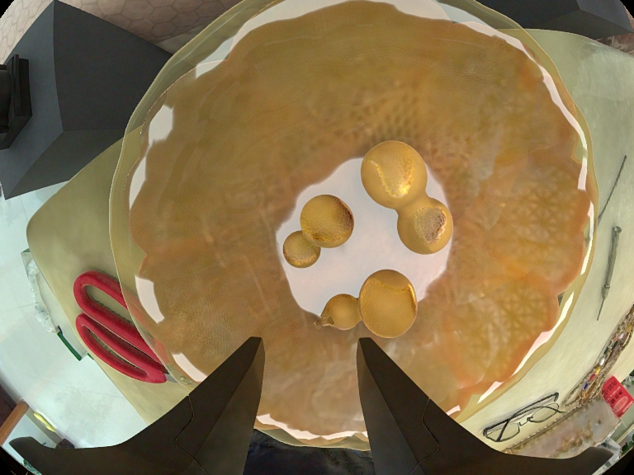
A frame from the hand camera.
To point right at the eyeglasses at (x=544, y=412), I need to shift 32 centimetres right and 23 centimetres down.
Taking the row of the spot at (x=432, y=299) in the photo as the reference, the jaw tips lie below it.
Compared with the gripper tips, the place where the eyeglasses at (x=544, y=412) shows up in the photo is lower.
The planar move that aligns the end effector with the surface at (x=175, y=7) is 16 centimetres left and 25 centimetres up.
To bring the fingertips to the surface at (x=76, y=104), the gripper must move 19 centimetres left, 12 centimetres up and 9 centimetres forward.
